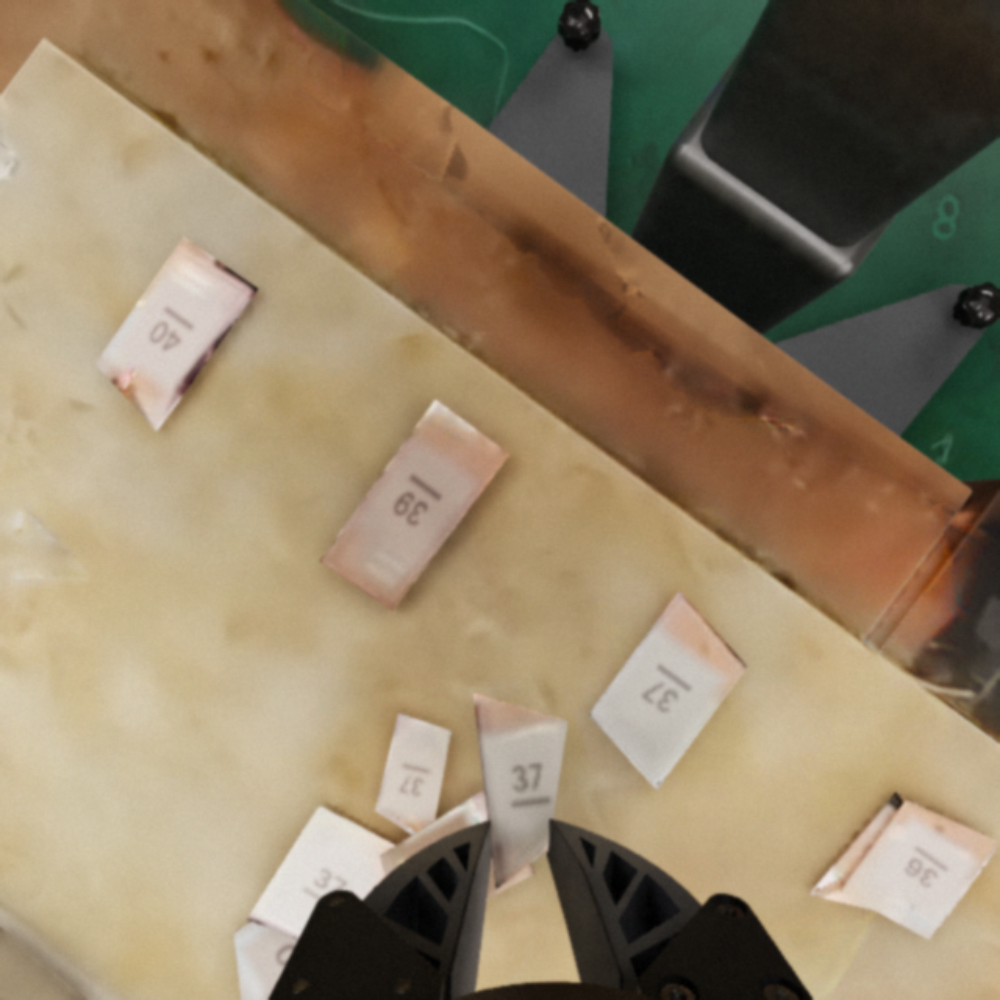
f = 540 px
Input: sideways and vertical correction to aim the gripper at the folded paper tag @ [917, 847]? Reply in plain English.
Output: In the wrist camera view, aligning the jaws with the folded paper tag @ [917, 847] takes a move of 13.6 centimetres to the right and 2.4 centimetres down.
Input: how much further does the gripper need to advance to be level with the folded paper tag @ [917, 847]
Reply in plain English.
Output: Depth-wise, along the approach, the folded paper tag @ [917, 847] lies in front of the fingers by 2.7 centimetres.
